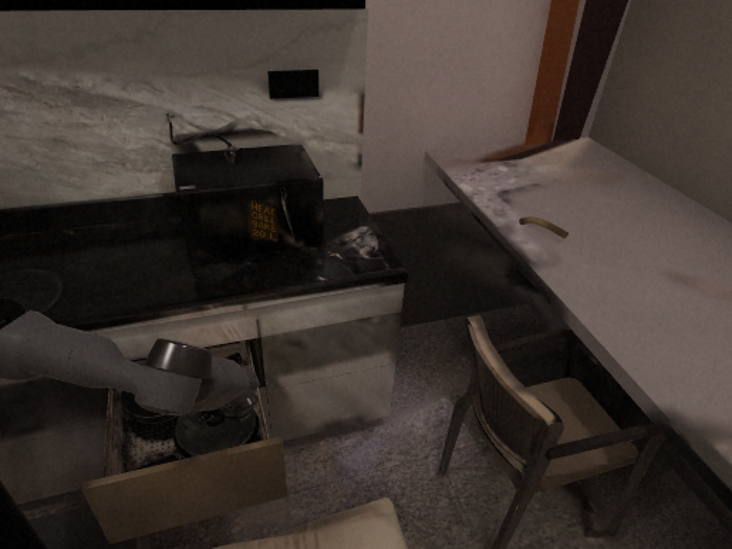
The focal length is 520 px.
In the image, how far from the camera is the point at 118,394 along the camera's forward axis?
1.564 metres

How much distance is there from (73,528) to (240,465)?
2.011 ft

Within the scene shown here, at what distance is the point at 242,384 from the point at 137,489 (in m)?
0.479

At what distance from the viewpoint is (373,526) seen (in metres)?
1.156

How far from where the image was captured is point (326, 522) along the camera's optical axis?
3.890ft

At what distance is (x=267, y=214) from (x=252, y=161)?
0.684 feet

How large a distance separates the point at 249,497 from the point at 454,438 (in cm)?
76.5

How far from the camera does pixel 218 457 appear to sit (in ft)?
4.172

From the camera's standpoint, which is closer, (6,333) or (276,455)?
(6,333)

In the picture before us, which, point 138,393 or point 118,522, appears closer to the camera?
point 138,393

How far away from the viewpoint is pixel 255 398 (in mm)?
1159

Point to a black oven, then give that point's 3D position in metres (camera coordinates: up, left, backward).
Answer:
(256, 208), at (0.201, 0.335, -1.599)

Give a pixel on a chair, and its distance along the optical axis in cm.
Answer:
(533,424), 130.6 cm

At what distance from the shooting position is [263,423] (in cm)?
140.8

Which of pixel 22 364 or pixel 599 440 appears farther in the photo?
pixel 599 440

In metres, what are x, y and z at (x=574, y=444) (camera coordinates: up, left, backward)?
(-0.447, -0.548, -1.339)

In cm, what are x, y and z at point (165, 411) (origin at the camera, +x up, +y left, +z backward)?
(-21.1, 30.8, -79.1)

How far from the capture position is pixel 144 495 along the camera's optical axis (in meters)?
1.268

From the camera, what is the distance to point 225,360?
1023 millimetres
